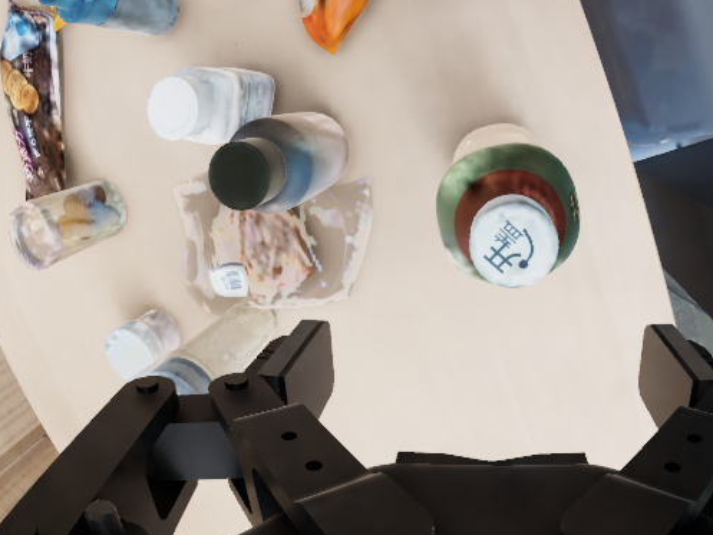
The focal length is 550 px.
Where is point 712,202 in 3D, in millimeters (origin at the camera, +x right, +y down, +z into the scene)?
(314, -52, 413)

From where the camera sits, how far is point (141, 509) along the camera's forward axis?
0.287 ft

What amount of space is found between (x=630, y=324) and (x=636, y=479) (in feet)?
1.259

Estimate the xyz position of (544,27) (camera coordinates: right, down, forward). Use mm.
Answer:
(129, -171, 348)

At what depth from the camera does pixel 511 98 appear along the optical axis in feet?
1.212

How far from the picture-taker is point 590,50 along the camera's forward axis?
1.132 feet

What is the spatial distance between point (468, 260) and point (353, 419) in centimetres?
29.8

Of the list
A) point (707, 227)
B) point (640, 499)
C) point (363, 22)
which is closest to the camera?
point (640, 499)

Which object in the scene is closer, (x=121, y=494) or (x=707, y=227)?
(x=121, y=494)

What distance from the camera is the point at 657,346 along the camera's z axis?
4.75 inches

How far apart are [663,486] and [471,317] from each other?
1.218 ft

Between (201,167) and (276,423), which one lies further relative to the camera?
(201,167)

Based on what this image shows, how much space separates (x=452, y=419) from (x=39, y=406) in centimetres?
48.9

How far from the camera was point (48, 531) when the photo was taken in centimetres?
6.5

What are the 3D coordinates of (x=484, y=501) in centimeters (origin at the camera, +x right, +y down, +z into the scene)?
(1.7, 3.4, 7.3)

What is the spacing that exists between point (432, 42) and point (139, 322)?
0.332m

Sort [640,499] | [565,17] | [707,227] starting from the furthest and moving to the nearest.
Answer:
[707,227] → [565,17] → [640,499]

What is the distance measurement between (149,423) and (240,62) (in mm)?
367

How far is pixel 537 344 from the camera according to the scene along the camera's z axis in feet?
1.390

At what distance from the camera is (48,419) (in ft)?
1.944

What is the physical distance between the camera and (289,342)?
0.438ft

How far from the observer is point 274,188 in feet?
0.980

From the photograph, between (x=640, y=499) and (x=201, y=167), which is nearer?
(x=640, y=499)
